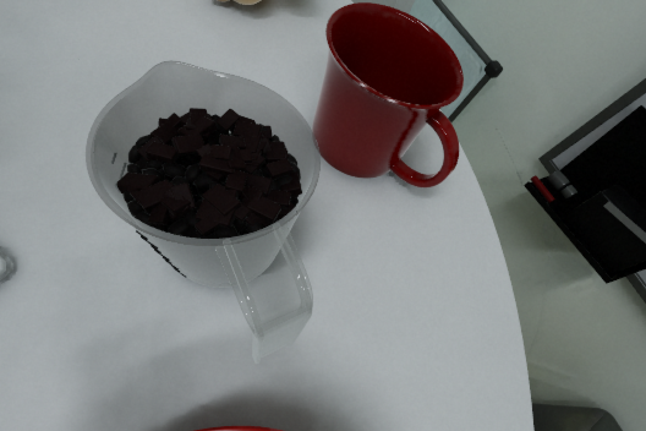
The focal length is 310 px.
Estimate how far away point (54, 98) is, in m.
0.200
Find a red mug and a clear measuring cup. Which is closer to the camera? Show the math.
Red mug: pixel (376, 45), depth ≈ 22.8 cm
Clear measuring cup: pixel (271, 314), depth ≈ 10.2 cm
Comparison: 10.2 < 22.8
Answer: clear measuring cup
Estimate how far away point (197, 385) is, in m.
0.158
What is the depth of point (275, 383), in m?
0.169
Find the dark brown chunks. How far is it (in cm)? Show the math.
Pixel: (261, 206)
Edges: (249, 201), (277, 215)
Span in the image = √((277 − 249)² + (215 − 201)²) = 31 px
Real span ≈ 1.3 cm
Distance = focal length × real span / span in the image = 310 × 1.3 / 31 = 13.0 cm
